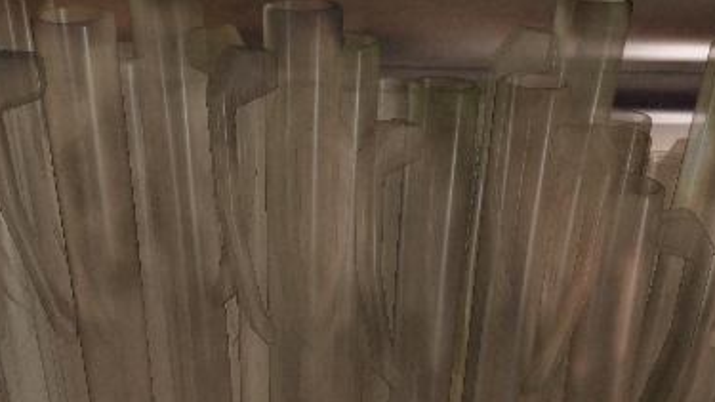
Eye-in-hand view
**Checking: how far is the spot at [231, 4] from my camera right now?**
10.1 cm

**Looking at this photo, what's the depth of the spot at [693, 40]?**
11.1 cm

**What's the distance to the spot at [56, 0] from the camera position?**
9.8 cm

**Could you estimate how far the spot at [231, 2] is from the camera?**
10.1 cm

